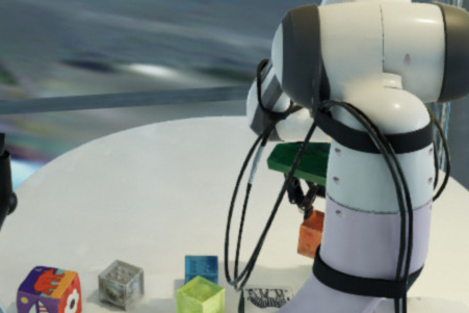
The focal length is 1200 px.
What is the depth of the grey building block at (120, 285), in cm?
200.0
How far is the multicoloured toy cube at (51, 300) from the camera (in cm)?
200.0
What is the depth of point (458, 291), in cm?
199.4
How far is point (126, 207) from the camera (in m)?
2.23
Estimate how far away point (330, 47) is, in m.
1.23
